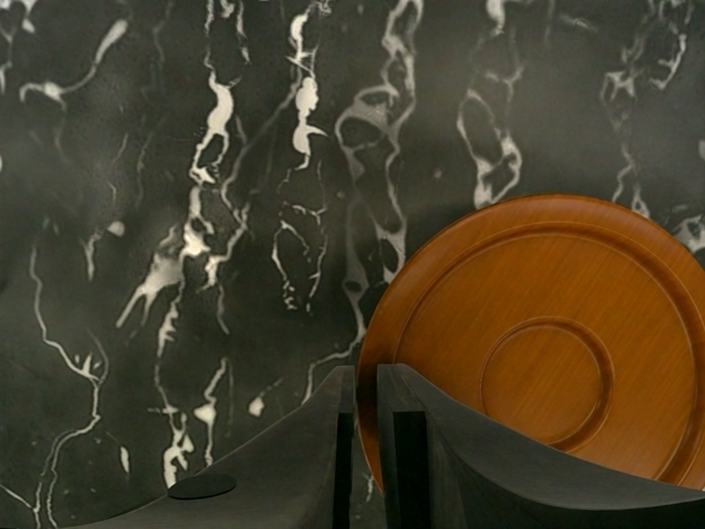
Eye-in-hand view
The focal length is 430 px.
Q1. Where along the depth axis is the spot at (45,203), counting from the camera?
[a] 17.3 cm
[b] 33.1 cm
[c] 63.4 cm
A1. a

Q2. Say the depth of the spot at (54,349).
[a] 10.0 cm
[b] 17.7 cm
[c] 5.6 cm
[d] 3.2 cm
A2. b

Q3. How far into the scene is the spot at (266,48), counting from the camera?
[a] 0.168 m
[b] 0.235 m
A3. a

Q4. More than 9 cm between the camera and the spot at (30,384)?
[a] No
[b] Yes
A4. b

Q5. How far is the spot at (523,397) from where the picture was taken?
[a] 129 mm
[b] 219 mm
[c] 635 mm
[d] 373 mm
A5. a

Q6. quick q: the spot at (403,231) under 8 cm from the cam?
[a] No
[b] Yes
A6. a

